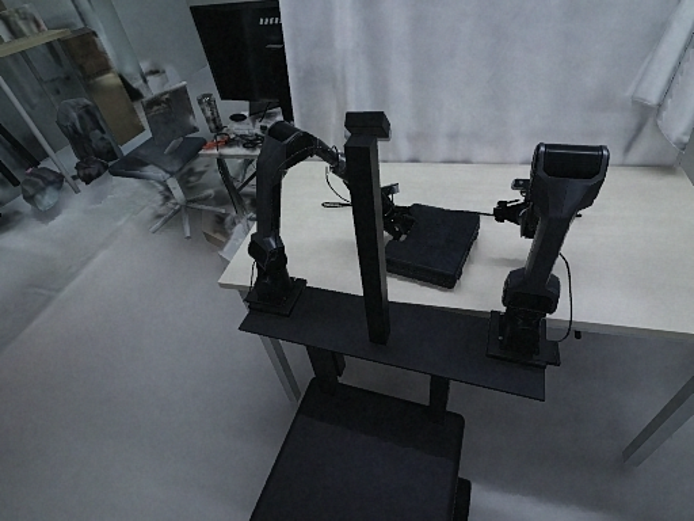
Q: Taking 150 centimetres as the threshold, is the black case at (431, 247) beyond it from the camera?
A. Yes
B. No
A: B. No
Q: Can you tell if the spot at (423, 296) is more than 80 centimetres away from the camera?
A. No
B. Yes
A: B. Yes
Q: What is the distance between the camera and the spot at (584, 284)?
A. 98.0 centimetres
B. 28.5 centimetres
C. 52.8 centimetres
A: A. 98.0 centimetres
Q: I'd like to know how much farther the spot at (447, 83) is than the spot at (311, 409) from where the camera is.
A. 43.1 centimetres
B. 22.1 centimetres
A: B. 22.1 centimetres
